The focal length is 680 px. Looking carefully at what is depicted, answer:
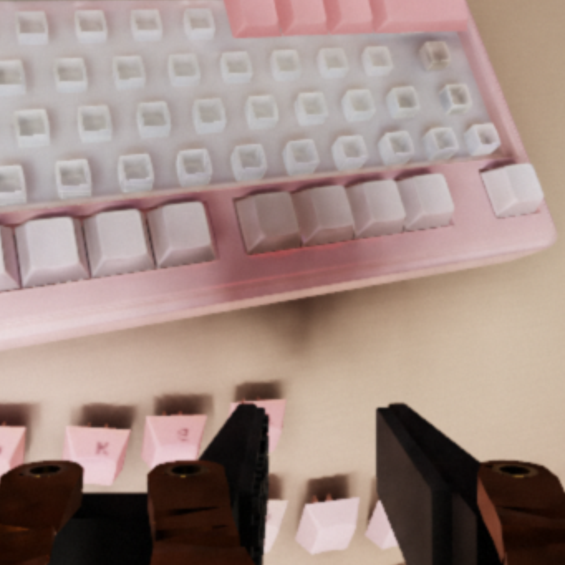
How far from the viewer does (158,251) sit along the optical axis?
0.664 feet

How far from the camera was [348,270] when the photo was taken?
22.1 centimetres

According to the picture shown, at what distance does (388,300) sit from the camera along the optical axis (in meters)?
0.257

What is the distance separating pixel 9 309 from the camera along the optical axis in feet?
0.615

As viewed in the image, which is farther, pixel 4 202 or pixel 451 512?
pixel 4 202

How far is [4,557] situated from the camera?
0.233 feet

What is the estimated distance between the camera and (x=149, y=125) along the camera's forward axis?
225mm

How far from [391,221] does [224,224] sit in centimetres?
5.4

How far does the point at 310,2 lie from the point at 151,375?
0.143 m

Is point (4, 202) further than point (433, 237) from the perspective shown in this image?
No

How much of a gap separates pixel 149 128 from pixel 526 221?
13.7 cm

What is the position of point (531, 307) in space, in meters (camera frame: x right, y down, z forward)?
(0.100, 0.010, 0.275)

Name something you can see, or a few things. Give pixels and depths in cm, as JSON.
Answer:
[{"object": "small pink keycap", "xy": [254, 19], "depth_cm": 23.5}]

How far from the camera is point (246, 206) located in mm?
212

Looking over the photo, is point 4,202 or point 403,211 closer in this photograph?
point 4,202

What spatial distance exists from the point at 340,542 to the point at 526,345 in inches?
4.27

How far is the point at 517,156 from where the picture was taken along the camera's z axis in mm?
255

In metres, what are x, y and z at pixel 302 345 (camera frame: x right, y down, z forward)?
(0.007, 0.022, 0.243)
